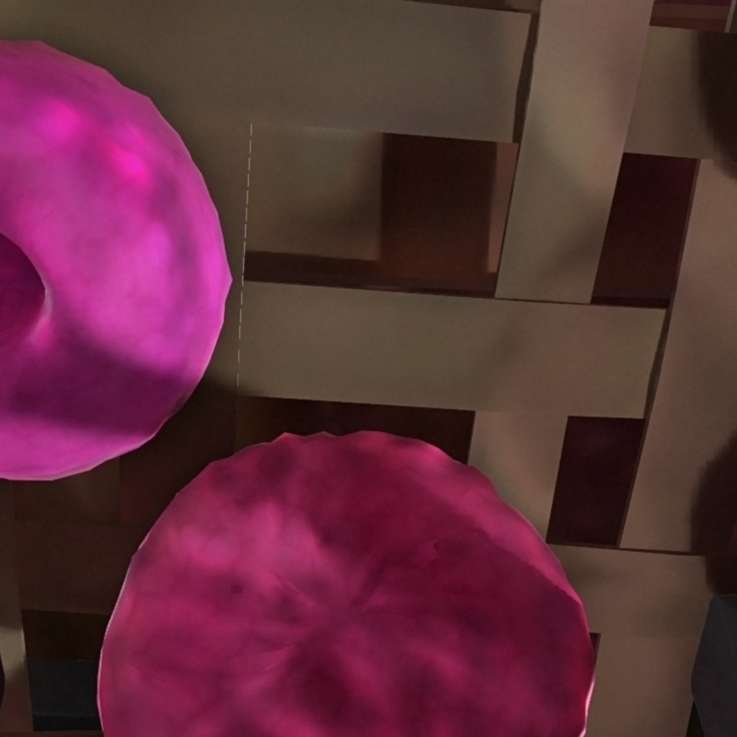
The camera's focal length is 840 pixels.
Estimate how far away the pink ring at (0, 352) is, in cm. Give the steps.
Actual size ≈ 5.3 cm
Edge pixels: (27, 40), (27, 480)
Size in the image = 480 − 40 = 440 px
Depth = focal length × actual size ÷ size in the image = 840 × 5.3 ÷ 440 = 10.1 cm
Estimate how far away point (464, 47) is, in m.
0.113
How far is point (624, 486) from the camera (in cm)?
54.3
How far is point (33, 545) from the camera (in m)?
0.132
